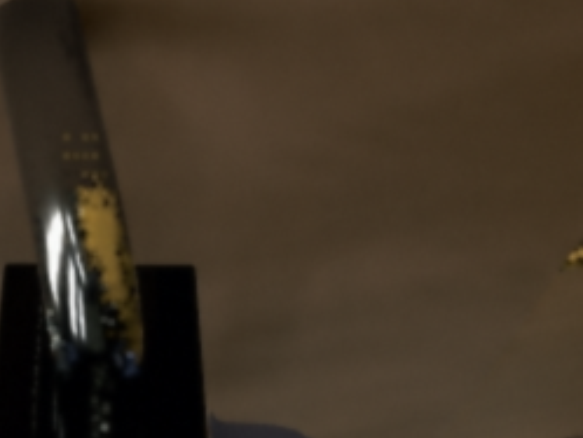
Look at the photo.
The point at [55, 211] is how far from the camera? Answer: Around 12.9 centimetres
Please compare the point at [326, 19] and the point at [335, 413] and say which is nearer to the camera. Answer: The point at [326, 19]
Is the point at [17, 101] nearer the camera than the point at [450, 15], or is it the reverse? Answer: The point at [17, 101]
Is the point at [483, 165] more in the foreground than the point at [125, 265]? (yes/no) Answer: No
